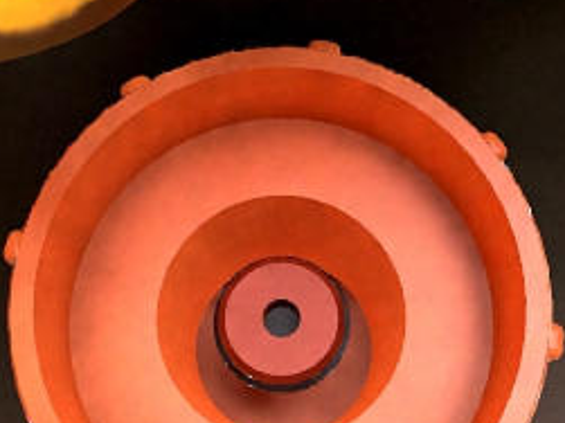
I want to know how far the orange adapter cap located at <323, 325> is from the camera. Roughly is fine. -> 5 inches
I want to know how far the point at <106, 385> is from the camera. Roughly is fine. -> 4 inches
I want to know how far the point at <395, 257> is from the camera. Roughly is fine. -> 5 inches
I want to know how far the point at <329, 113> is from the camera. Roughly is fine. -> 5 inches
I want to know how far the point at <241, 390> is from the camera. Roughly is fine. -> 6 inches
